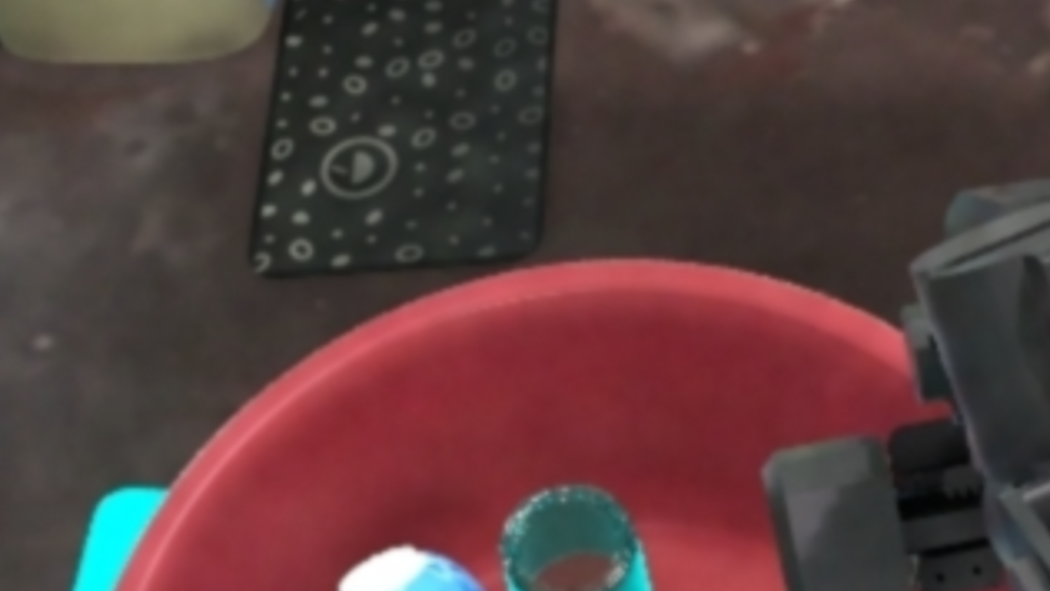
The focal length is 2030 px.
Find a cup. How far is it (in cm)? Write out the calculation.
Location: (596, 546)
Endpoints: (505, 569), (643, 569)
Apparent span = 643 - 505 = 138 px
Real span ~ 6.3 cm
Depth = focal length * real span / apparent span = 2030 * 6.3 / 138 = 92.7 cm
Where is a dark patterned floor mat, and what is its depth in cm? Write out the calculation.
Location: (440, 14)
Endpoints: (269, 94), (551, 111)
Apparent span = sqrt((551 - 269)**2 + (111 - 94)**2) = 283 px
Real span ~ 29.8 cm
Depth = focal length * real span / apparent span = 2030 * 29.8 / 283 = 213.8 cm
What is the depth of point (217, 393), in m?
1.917
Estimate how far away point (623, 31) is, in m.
2.058
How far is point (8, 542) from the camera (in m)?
1.873
